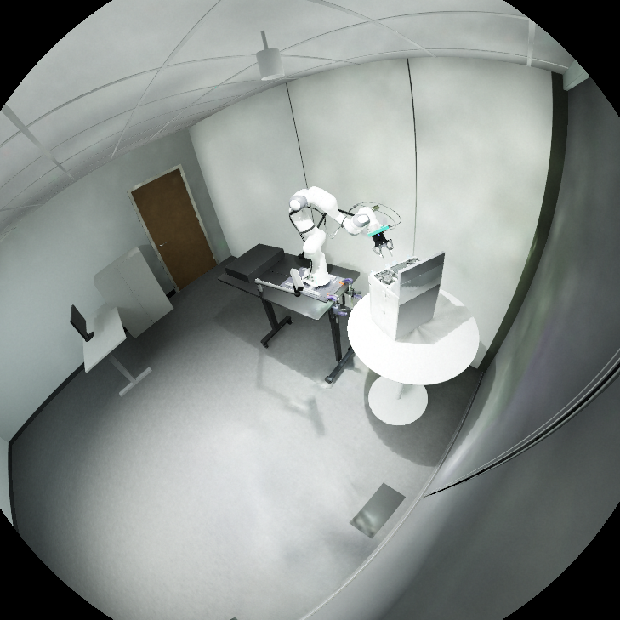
Query: What is the distance between the camera and the toy stove at column 412, row 287? Reply in plain English.
Result: Looks like 4.2 feet.
Query: What is the distance between the camera and the spot at column 282, row 59? Reply in plain English.
Result: Looks like 3.2 feet.
Query: What is the distance between the camera and the spot at column 251, row 288? Reply in plain English.
Result: Looks like 6.9 feet.
Query: What is the distance between the camera and the spot at column 292, row 69? Reply in plain English.
Result: Looks like 4.0 feet.
Query: What is the distance between the camera and the spot at column 354, row 338? Reply in plain English.
Result: Looks like 5.2 feet.
Query: What is the distance between the camera and the spot at column 446, row 317? Reply in plain English.
Result: Looks like 5.1 feet.
